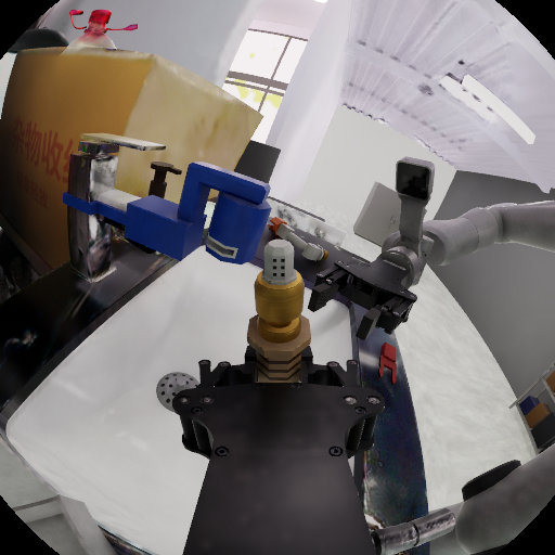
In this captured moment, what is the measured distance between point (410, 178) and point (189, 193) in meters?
0.23

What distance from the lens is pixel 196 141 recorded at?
1.375 ft

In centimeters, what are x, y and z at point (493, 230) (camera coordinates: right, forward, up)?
(44.5, 35.3, 9.7)

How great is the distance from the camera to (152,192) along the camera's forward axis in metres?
0.30

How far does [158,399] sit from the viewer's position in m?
0.30

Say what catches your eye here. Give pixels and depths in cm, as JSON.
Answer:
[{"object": "clip", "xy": [389, 357], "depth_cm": 30.6}, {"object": "tap", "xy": [91, 179], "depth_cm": 17.5}, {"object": "tan cylinder", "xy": [283, 339], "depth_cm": 11.9}, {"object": "grey perforated cylinder", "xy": [279, 257], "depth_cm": 10.2}, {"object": "blue attachment", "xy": [233, 221], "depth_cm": 18.0}, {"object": "pump bottle", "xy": [159, 184], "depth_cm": 30.2}]

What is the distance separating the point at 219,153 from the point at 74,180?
16.74 inches

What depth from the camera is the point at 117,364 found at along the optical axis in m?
0.26

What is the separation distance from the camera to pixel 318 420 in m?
0.08

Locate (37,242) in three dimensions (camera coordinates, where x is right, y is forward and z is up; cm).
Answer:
(-55.6, 36.2, 8.2)

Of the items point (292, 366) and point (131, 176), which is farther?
point (131, 176)

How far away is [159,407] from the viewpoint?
29.1 centimetres

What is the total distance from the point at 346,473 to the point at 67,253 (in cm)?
53.8

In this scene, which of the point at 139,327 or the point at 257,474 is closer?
the point at 257,474

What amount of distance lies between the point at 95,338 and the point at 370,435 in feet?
0.88

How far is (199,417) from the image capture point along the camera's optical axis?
0.08 meters

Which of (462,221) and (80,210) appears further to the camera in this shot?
(462,221)

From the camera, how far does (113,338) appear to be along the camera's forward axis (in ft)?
0.79
